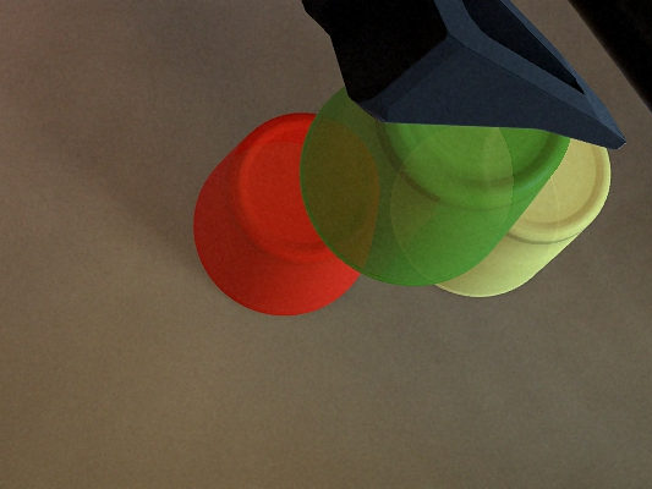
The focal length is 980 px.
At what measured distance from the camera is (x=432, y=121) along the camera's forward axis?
16.9 centimetres

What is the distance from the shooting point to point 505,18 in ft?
0.671

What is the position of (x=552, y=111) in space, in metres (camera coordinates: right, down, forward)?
(0.043, -0.025, 0.185)

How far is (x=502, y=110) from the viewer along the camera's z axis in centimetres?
17.6

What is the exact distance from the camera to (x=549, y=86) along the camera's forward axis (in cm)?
18.4

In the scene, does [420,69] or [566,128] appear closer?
[420,69]

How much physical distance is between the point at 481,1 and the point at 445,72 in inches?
2.05

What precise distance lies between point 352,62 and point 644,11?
9.5 centimetres

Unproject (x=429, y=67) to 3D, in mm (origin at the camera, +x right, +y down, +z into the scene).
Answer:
(17, -28, 156)

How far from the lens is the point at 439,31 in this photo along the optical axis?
154 millimetres

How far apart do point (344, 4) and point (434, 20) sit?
0.068ft

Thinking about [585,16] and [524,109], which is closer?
[585,16]

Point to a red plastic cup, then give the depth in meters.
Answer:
(253, 219), 0.329 meters

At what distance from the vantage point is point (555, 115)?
187mm

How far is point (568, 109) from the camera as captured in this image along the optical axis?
0.187 m

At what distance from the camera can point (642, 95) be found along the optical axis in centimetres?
7.7

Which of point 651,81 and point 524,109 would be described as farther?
point 524,109
